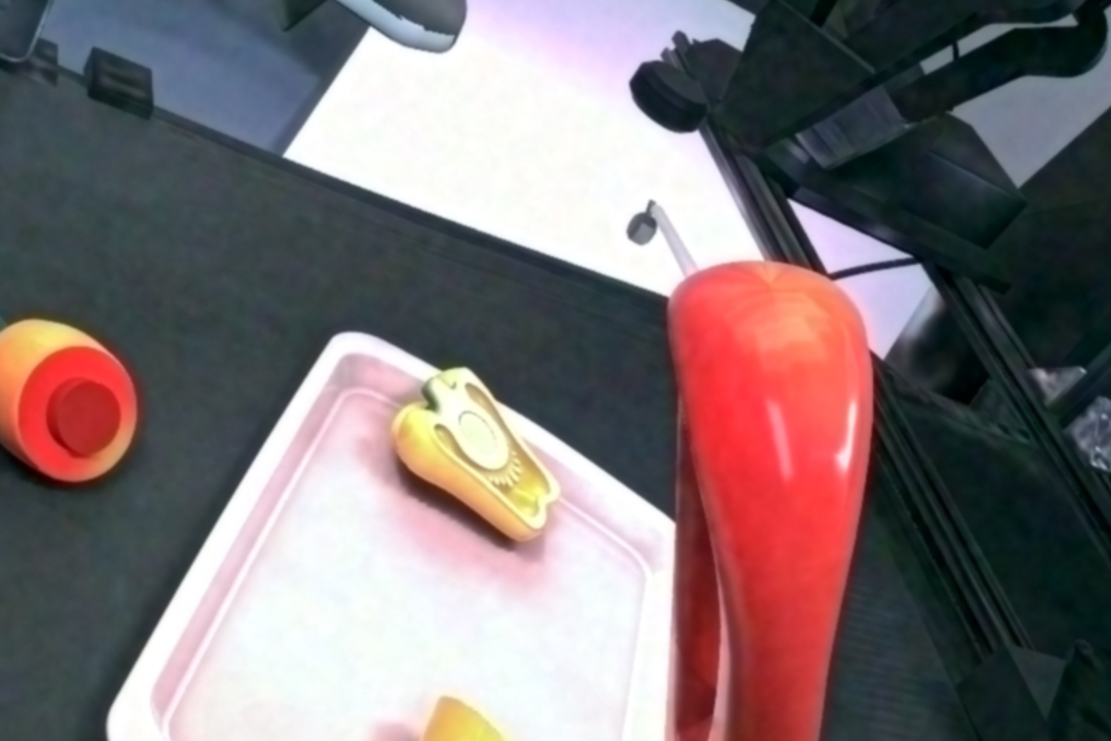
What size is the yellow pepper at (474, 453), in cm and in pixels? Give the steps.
Actual size ≈ 5.7 cm
Edge pixels: (422, 401), (546, 525)
Apparent size = √((546 - 422)² + (525 - 401)²) = 175 px
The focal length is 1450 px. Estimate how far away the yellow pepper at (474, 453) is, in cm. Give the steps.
Depth = focal length · actual size / apparent size = 1450 · 5.7 / 175 = 47.2 cm
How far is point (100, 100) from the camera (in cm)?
52.8
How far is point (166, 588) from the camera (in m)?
0.385
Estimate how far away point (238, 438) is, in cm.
44.2
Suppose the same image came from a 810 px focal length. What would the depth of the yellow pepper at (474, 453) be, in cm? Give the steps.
Depth = focal length · actual size / apparent size = 810 · 5.7 / 175 = 26.4 cm
